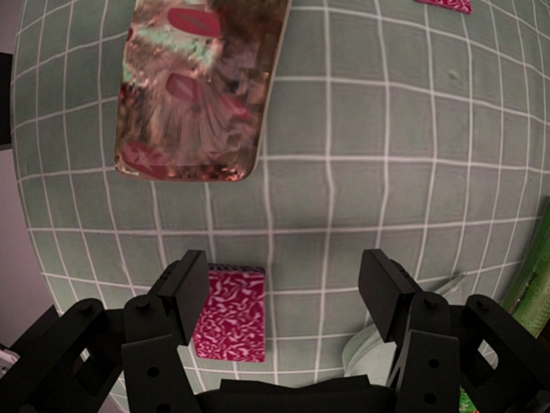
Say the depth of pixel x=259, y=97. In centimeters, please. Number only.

11

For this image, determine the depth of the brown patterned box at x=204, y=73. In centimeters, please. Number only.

11

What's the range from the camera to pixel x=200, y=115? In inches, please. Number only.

4

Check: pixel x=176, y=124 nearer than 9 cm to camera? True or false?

false

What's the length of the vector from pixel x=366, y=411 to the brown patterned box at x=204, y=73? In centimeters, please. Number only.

13

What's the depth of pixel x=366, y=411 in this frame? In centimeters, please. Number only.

4

